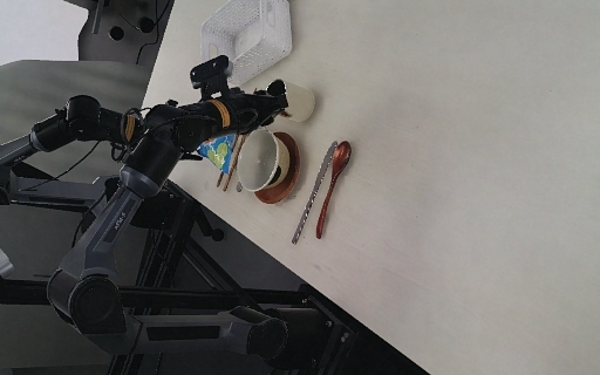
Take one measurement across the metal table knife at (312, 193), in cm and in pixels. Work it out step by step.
Real size ≈ 21.1 cm
Opposite edges: (292, 243), (334, 140)
Apparent size = sqrt((334 - 292)^2 + (243 - 140)^2) = 111 px
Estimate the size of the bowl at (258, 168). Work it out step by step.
Real size ≈ 12.4 cm
Opposite edges: (263, 128), (263, 189)
Apparent size = 189 - 128 = 61 px
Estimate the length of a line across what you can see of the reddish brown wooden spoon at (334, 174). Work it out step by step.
Real size ≈ 17.5 cm
Opposite edges: (316, 232), (346, 141)
Apparent size = sqrt((346 - 316)^2 + (232 - 141)^2) = 96 px
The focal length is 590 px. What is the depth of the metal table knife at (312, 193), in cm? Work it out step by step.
Depth = focal length * real size / apparent size = 590 * 21.1 / 111 = 112.2 cm
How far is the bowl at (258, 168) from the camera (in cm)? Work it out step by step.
Depth = focal length * real size / apparent size = 590 * 12.4 / 61 = 119.9 cm
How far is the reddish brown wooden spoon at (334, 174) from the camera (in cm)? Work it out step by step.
Depth = focal length * real size / apparent size = 590 * 17.5 / 96 = 107.6 cm
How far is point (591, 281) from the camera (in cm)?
72.1
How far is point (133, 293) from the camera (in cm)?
109.9
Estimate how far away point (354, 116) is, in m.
1.064
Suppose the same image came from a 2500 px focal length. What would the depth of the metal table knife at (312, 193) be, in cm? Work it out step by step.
Depth = focal length * real size / apparent size = 2500 * 21.1 / 111 = 475.2 cm
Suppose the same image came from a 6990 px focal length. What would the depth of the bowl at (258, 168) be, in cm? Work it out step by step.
Depth = focal length * real size / apparent size = 6990 * 12.4 / 61 = 1420.9 cm
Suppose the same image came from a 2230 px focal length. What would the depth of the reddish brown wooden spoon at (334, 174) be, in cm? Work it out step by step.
Depth = focal length * real size / apparent size = 2230 * 17.5 / 96 = 406.5 cm
